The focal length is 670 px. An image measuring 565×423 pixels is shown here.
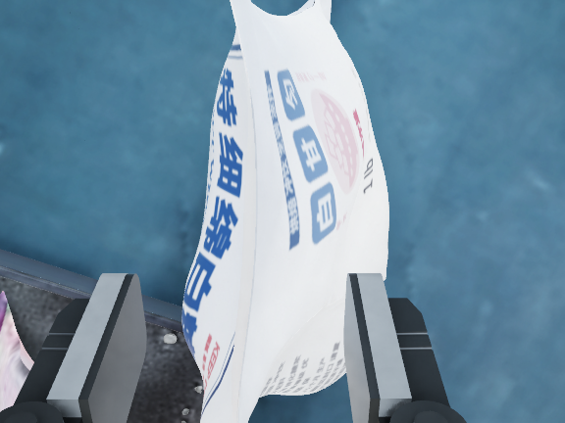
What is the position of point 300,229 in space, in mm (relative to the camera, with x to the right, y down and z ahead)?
(4, 4, 157)

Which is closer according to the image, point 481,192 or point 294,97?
point 294,97

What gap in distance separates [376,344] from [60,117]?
0.715ft

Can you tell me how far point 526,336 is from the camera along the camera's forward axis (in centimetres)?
33.3

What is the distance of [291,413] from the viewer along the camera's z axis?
0.33m

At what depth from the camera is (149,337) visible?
30.5 centimetres

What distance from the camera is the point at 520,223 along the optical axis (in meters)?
0.32

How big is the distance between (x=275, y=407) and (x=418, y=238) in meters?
0.11

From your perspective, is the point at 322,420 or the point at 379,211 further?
the point at 322,420

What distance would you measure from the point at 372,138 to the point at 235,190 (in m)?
0.06

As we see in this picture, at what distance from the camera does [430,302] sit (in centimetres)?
32.4

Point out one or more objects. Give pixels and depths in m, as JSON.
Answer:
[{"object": "white sugar bag", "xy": [326, 222], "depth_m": 0.169}]

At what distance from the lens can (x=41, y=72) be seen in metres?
0.29

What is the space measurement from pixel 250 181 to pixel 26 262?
0.20 m

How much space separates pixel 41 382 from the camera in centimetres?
11.4

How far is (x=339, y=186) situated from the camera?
0.588 ft

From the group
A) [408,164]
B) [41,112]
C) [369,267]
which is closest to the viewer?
[369,267]

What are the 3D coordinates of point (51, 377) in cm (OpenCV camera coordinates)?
(-4.0, 2.9, 11.5)
